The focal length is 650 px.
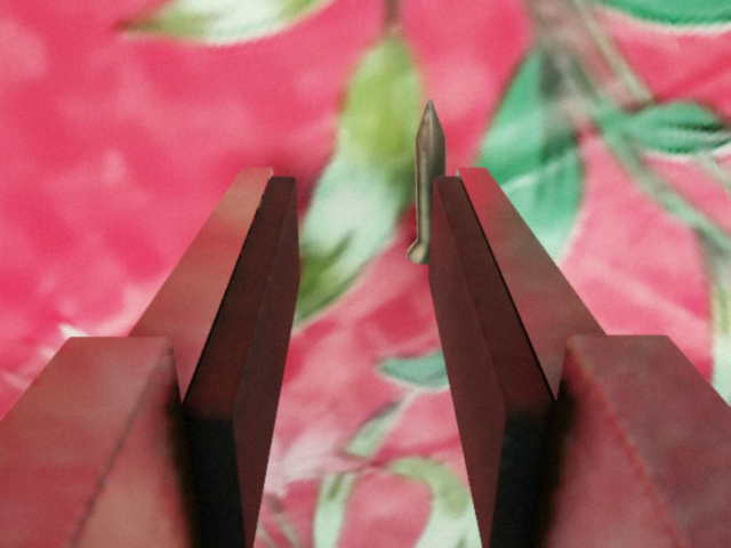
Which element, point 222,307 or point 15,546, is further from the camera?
point 222,307

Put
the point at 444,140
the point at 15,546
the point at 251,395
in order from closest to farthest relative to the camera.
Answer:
the point at 15,546, the point at 251,395, the point at 444,140

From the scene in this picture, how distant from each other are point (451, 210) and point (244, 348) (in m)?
0.033

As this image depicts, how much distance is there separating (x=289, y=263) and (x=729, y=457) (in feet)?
0.172

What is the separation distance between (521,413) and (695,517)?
0.051ft

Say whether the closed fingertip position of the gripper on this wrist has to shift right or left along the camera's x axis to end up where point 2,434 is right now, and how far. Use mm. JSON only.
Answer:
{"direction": "left", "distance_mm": 17}

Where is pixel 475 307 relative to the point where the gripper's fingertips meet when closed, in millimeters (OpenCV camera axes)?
(9, 9, -33)

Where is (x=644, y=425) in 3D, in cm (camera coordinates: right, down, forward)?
(1.3, 0.7, 3.1)

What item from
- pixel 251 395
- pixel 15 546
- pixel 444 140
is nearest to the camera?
pixel 15 546

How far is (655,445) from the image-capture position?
3.0 centimetres

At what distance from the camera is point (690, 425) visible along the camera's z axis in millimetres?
31

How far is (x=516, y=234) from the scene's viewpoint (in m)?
0.064

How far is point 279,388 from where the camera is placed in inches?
2.56

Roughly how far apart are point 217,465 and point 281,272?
0.027m

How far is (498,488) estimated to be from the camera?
0.145 ft

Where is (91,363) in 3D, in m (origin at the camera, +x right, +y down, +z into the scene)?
(-0.015, 0.005, 0.036)

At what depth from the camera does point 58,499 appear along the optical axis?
2.7 cm

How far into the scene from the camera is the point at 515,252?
6.0 cm

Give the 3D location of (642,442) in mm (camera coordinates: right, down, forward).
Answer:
(13, 8, 30)

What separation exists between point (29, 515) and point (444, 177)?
0.063 metres

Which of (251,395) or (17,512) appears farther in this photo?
(251,395)

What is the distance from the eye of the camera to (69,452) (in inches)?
1.16

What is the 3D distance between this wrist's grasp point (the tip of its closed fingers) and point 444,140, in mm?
21

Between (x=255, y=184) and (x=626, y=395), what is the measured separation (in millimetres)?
53

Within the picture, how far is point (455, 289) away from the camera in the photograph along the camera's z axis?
6.4cm

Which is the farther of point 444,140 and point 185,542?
point 444,140
